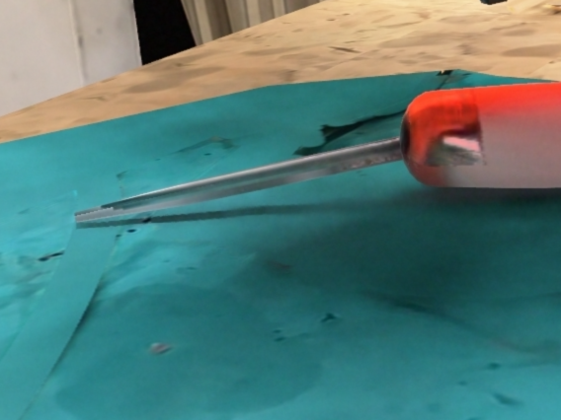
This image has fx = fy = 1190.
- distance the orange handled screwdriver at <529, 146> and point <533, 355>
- The distance separating the orange handled screwdriver at <529, 146> and point <533, 355> is roughly 2.9 inches.
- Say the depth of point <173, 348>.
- The photo places point <173, 348> at a depth of 8.4 inches.
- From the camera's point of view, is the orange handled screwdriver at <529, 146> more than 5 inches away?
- Yes.
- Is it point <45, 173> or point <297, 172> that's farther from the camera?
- Of the two, point <45, 173> and point <297, 172>, the farther is point <45, 173>.
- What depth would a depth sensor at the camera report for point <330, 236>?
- Judging by eye, point <330, 236> is 10.2 inches from the camera.
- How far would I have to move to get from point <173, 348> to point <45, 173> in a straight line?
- The vector from point <173, 348> to point <45, 173> has a length of 4.9 inches.
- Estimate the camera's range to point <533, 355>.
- The depth of point <533, 355> is 7.8 inches.
